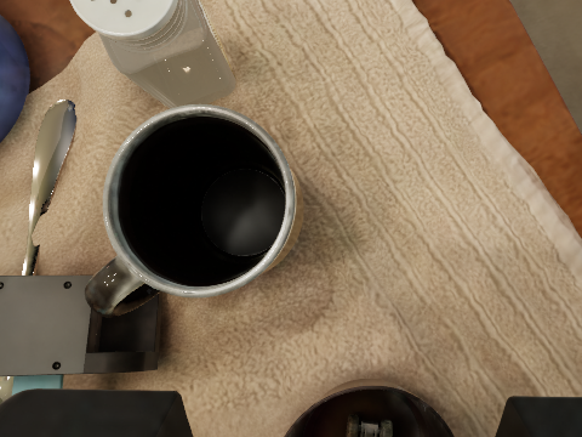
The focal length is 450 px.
Which is closer: the dark brown mug at pixel [216, 223], the clear shaker jar at pixel [171, 73]? Use a full sentence.
Answer: Of the dark brown mug at pixel [216, 223] and the clear shaker jar at pixel [171, 73], the lower depth value goes to the clear shaker jar.
Which is closer: the spoon at pixel [52, 153], the small toy buggy at pixel [388, 431]? Use a full sentence.
Answer: Of the spoon at pixel [52, 153] and the small toy buggy at pixel [388, 431], the lower depth value goes to the small toy buggy.
Which is closer: point [547, 390], point [90, 11]? Use a full sentence.
Answer: Of point [547, 390] and point [90, 11], the lower depth value goes to point [90, 11].
